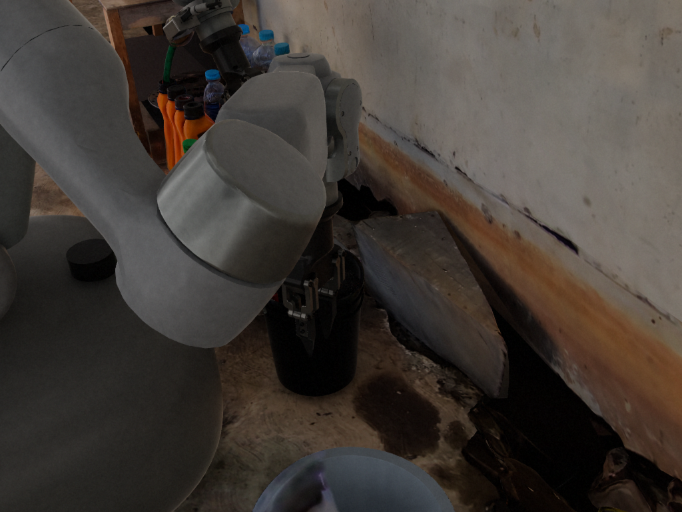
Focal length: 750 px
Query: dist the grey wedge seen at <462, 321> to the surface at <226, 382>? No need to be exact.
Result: 39 cm.
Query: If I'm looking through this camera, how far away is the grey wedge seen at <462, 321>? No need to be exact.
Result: 113 cm.
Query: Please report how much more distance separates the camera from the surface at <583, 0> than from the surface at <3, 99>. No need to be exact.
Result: 39 cm.
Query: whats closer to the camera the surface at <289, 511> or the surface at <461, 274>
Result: The surface at <289, 511>.
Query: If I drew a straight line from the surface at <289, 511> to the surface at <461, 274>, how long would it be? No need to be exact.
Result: 46 cm.
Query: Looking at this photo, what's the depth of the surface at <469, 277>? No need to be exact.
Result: 115 cm.
